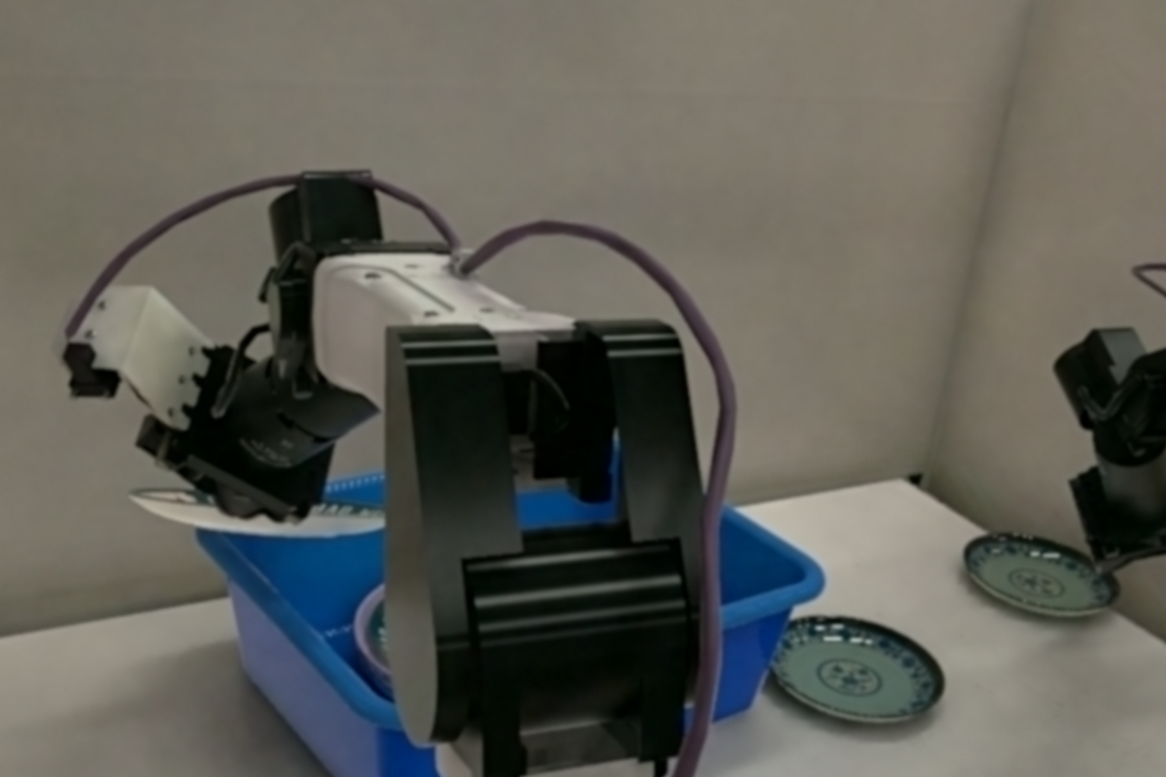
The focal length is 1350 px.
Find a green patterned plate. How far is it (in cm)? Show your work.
Pixel: (1017, 579)
Endpoints: (961, 552), (1118, 597)
Span in the image = sqrt((1118 - 961)^2 + (597 - 552)^2) = 163 px
Actual span ≈ 15.0 cm
Distance from the camera = focal length * actual span / span in the image = 1350 * 15.0 / 163 = 124.2 cm
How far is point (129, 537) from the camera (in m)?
1.101
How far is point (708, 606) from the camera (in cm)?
37.8
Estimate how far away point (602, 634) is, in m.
0.396
